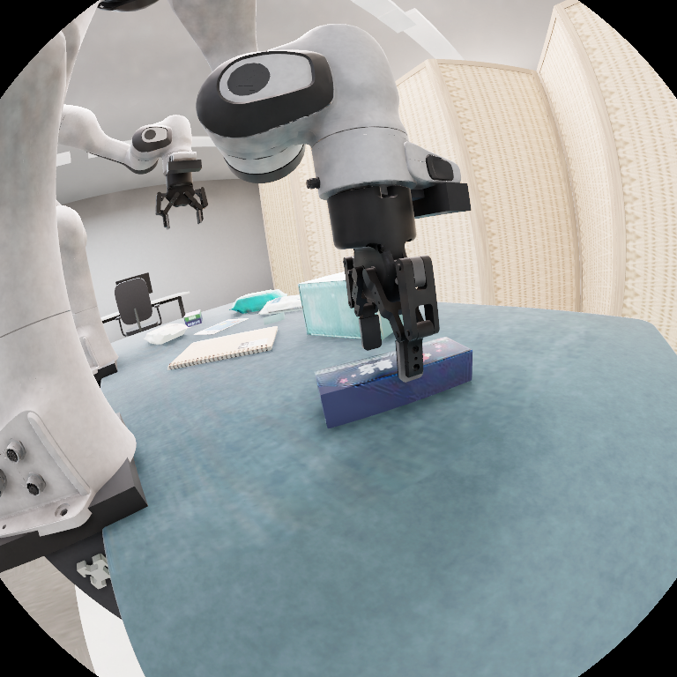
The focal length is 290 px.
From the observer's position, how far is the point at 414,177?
0.660 feet

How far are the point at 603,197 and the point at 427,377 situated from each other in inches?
36.66

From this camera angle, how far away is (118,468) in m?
0.173

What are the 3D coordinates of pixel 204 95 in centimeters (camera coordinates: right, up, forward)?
(-10.2, 18.6, 14.6)

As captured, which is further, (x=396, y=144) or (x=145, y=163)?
(x=145, y=163)

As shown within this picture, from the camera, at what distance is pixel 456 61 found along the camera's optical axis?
0.727m

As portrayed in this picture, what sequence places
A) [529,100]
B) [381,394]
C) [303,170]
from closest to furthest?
[381,394] → [529,100] → [303,170]

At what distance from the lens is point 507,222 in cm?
92.3

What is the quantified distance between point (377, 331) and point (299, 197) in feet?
4.253

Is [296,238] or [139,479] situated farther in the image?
[296,238]

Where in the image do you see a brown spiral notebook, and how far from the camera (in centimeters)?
[248, 338], 56.4 centimeters

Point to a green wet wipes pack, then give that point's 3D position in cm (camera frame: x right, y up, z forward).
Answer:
(255, 301), at (-27.0, 12.1, 89.5)

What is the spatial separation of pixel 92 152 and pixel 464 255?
1.335m

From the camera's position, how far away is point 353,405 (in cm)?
24.9

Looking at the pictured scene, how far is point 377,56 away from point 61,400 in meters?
0.374

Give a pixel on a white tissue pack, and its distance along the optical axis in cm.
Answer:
(162,333), 68.6 cm

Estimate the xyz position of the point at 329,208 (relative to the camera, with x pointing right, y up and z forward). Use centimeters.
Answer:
(-0.8, 11.1, 22.8)

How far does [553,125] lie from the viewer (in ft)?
2.451

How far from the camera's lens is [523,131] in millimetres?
793

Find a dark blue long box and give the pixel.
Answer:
[363, 376]

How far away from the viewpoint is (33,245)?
117 mm
